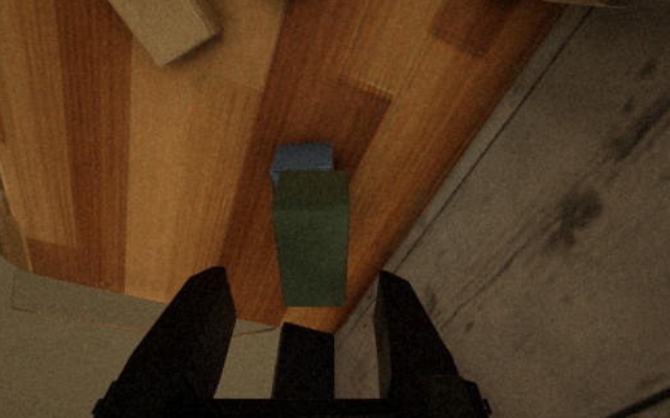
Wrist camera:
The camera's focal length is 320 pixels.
In this image, the depth of the spot at (x=228, y=88) is roughly 0.148 m.
The blue block at pixel (x=312, y=150) lies at roughly 0.156 m from the camera.
The nearer to the camera, of the rectangular wooden block at pixel (x=148, y=8) and the spot at (x=121, y=110), is the rectangular wooden block at pixel (x=148, y=8).
Relative to the camera, the green arch block at pixel (x=318, y=196) sits at a depth of 0.124 m.
The image puts the spot at (x=283, y=407) at a depth of 0.080 m.
Looking through the camera, the spot at (x=512, y=39) is about 0.138 m away.
The depth of the spot at (x=139, y=361) is 0.079 m.
